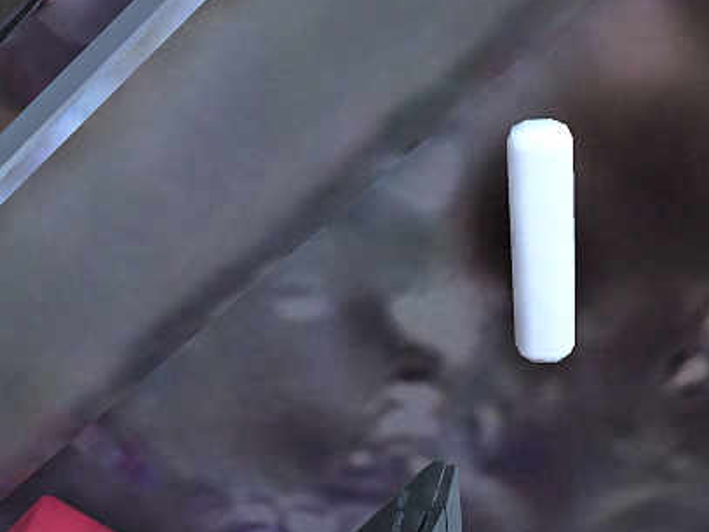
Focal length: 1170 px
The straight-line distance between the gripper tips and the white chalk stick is 4.4 centimetres.
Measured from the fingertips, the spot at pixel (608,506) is 7.5 centimetres away.
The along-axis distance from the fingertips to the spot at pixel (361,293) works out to 4.5 centimetres.
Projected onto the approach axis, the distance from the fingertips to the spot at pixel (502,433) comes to 4.1 centimetres.
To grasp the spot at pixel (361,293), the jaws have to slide left.
